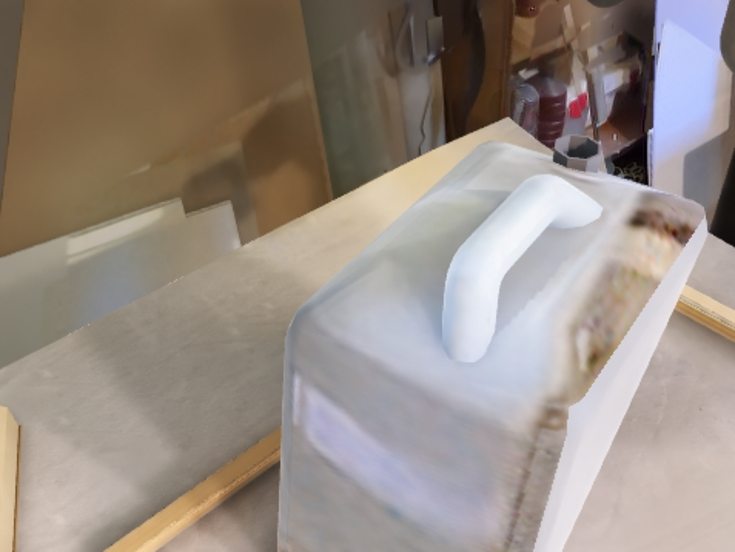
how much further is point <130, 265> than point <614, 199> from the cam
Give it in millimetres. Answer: 826 mm.
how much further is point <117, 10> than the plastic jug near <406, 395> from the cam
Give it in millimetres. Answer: 760 mm.
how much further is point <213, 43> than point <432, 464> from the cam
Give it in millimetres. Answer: 842 mm.
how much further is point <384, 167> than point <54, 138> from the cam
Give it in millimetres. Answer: 467 mm.
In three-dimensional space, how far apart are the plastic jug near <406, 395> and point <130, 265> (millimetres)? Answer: 938 mm.
